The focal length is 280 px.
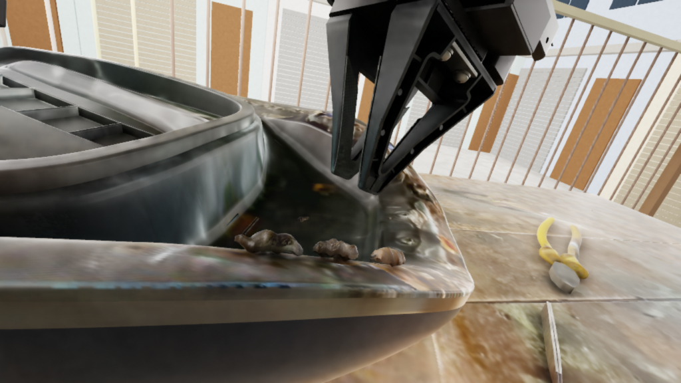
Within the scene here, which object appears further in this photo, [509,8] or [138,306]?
[509,8]

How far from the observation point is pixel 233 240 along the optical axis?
0.21 m

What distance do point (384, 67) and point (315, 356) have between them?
114 mm

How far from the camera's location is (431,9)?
3.97 inches

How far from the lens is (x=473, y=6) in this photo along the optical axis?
0.13m

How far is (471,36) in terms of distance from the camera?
0.12 m

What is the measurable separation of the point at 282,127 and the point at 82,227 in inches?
9.35

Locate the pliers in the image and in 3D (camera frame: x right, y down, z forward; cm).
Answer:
(562, 265), at (29.8, 10.0, 38.1)

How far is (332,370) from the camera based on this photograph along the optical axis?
0.11m

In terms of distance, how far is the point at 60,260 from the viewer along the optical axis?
65 mm

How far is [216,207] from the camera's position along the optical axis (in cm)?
20.7

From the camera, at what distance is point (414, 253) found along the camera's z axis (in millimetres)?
185

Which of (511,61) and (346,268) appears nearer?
(346,268)

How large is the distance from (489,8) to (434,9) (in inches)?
0.86

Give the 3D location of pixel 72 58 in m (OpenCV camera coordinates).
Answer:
(-0.327, -0.162, 0.347)

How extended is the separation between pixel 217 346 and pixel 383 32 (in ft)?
0.49

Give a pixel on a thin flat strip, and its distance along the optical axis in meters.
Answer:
(552, 355), 0.232 meters

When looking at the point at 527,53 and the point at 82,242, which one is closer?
the point at 82,242

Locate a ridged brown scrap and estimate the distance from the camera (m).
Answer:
[396,260], 0.116 m

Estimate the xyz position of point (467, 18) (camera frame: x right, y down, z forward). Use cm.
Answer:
(5.1, -6.9, 11.3)
